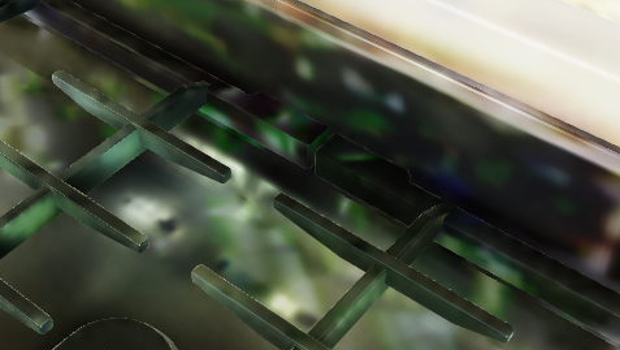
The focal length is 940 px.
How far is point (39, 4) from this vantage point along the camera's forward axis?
58.2 centimetres

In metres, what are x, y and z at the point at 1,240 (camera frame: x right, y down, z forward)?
(-0.145, 0.031, 0.438)

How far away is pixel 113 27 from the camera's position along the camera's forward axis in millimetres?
558

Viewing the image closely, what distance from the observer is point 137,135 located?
19.14 inches

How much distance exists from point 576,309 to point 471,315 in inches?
2.36

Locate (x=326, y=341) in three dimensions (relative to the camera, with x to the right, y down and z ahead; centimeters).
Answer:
(0.7, 7.1, 39.8)

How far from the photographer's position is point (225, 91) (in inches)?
20.33

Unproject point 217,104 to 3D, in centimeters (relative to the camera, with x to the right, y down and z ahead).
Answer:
(-5.1, -3.9, 51.9)

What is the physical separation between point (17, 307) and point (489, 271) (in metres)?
0.218

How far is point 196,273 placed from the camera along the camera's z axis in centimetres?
41.1

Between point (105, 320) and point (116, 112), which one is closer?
point (105, 320)

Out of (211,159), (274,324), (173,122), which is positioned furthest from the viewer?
(173,122)

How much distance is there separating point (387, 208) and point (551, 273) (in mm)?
88

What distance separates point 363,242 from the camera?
0.425 metres

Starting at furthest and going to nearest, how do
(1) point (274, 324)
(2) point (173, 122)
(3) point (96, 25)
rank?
(3) point (96, 25) > (2) point (173, 122) > (1) point (274, 324)

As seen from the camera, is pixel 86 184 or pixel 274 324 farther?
pixel 86 184

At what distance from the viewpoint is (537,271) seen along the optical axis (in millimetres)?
430

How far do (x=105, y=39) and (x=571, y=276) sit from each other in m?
0.299

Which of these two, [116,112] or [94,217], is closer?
[94,217]

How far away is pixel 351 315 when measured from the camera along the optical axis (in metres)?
0.408

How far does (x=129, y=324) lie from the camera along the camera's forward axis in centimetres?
43.0

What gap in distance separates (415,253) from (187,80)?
17.1 cm

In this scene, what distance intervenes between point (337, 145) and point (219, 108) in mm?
76
